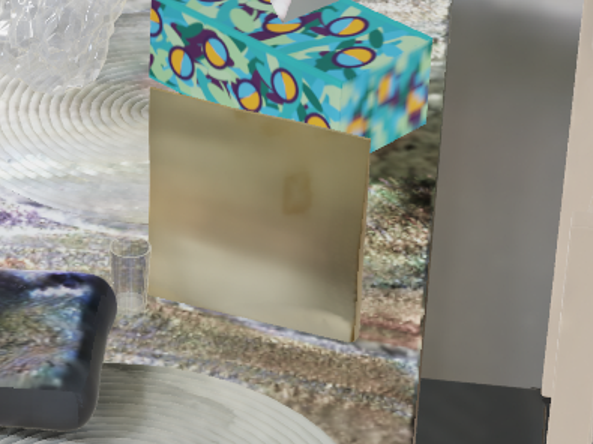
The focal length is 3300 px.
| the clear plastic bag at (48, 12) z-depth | 2.73 m |
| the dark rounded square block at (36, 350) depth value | 2.38 m |
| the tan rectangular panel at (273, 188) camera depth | 2.44 m |
